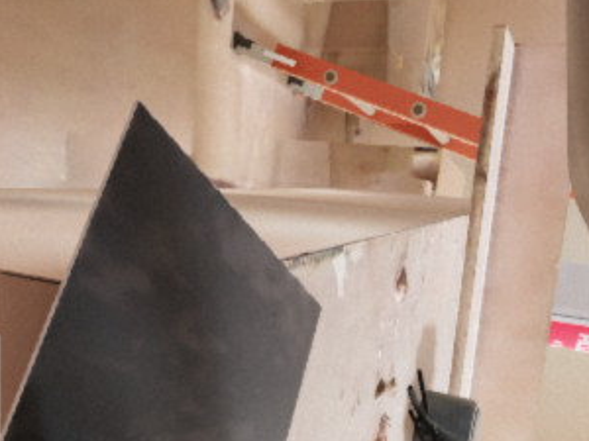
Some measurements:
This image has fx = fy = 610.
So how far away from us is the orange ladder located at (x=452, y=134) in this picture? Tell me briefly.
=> 1.435 m or so.
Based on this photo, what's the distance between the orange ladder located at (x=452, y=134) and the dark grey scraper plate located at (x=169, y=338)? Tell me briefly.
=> About 1.372 m, straight-line.
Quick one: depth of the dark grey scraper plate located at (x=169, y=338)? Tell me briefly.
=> 0.140 m.
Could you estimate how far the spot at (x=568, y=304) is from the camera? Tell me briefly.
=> Depth: 1.026 m.
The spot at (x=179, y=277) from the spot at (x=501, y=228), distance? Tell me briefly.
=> About 0.559 m apart.
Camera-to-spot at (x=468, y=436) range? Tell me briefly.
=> Looks like 0.432 m.
